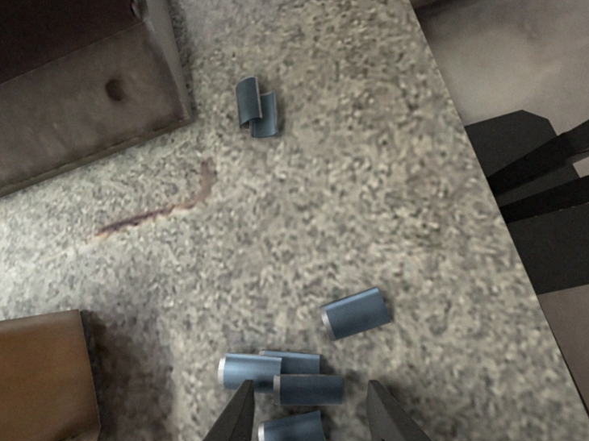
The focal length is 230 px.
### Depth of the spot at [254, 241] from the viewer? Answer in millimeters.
103 mm.

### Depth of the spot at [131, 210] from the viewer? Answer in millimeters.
116 mm.

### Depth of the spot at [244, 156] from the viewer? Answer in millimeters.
112 mm.

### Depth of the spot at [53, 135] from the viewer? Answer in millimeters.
120 mm.

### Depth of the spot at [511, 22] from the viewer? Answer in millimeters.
1142 mm.

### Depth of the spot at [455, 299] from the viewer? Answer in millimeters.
85 mm.

